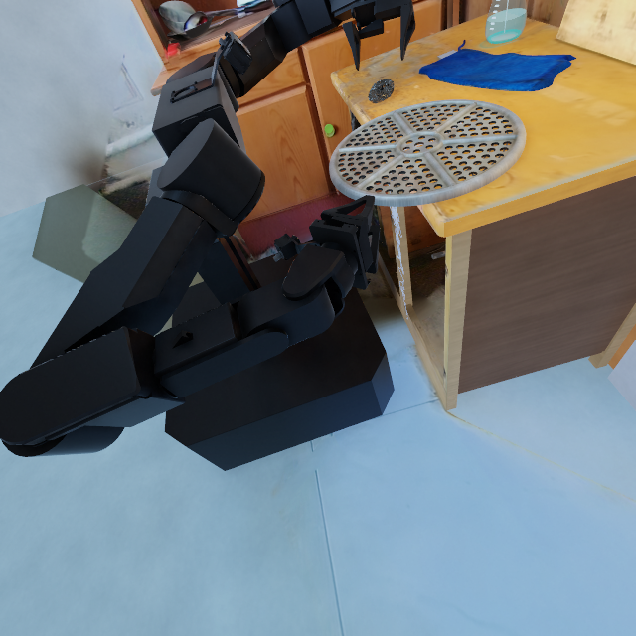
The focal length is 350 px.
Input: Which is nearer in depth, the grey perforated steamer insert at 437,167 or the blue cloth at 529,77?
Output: grey perforated steamer insert
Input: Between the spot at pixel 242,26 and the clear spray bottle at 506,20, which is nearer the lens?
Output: clear spray bottle at 506,20
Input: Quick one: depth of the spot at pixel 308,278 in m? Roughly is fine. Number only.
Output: 0.40
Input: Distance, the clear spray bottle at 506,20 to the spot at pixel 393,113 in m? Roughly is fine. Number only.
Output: 0.35
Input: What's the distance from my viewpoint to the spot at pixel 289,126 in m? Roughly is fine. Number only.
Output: 1.23
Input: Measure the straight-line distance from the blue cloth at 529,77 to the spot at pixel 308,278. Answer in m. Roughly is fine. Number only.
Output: 0.59
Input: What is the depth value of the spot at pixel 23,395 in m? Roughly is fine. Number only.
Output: 0.37
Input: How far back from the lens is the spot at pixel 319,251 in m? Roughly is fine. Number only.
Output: 0.42
